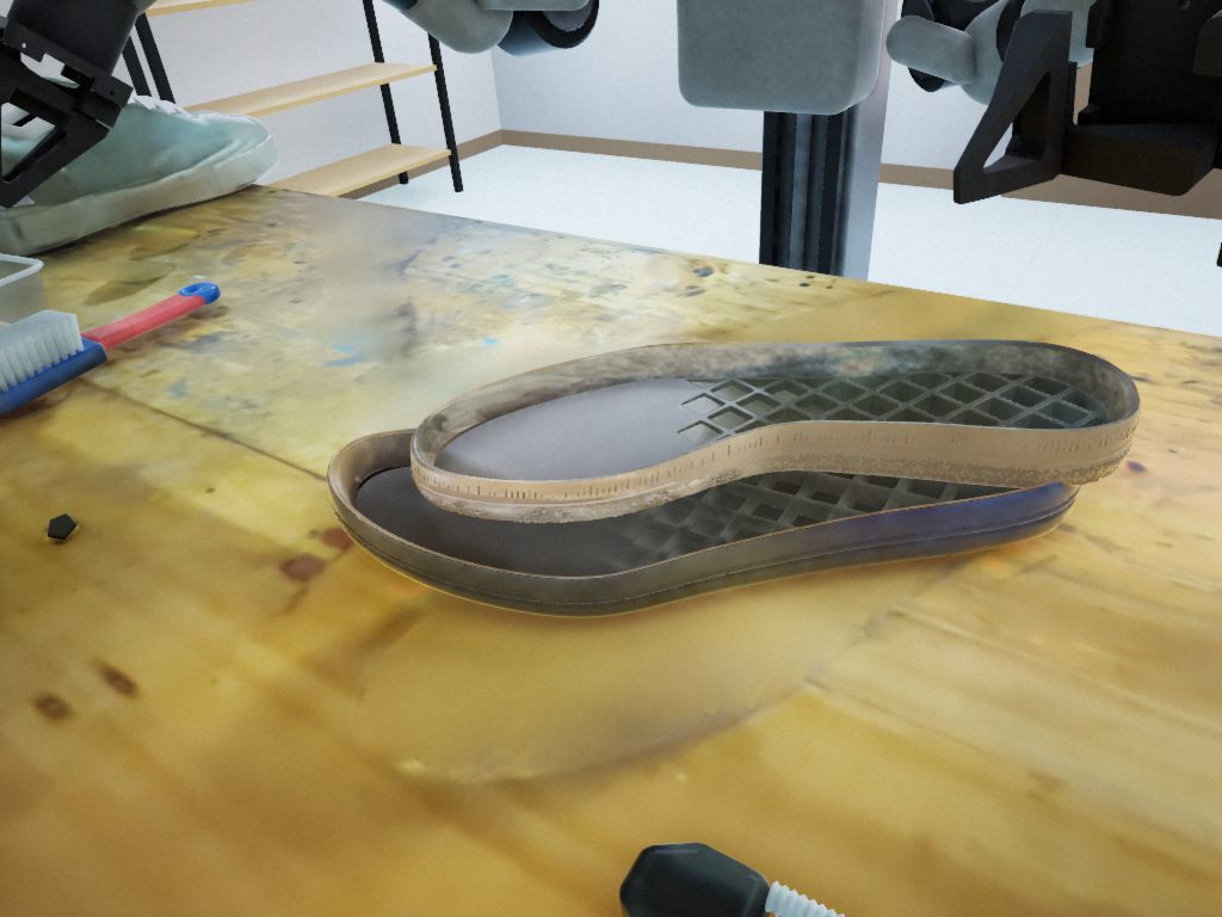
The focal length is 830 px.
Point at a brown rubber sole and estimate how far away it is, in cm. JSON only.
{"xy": [652, 434], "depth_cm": 31.2}
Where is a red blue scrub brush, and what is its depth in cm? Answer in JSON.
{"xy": [44, 345], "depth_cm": 43.6}
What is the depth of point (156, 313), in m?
0.49
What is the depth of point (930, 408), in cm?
31.6
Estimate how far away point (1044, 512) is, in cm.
28.0
